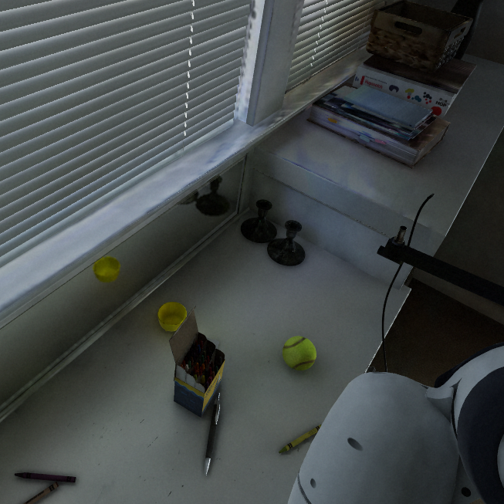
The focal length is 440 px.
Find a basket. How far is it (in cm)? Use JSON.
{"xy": [397, 29], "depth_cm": 115.6}
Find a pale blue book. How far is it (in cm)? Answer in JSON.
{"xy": [387, 103], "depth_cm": 110.8}
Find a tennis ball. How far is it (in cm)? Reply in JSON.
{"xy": [303, 352], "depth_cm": 81.5}
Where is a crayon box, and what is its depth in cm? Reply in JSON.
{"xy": [190, 397], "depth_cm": 74.7}
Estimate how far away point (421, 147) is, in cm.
100.7
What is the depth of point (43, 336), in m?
0.742
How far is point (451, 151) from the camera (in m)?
1.107
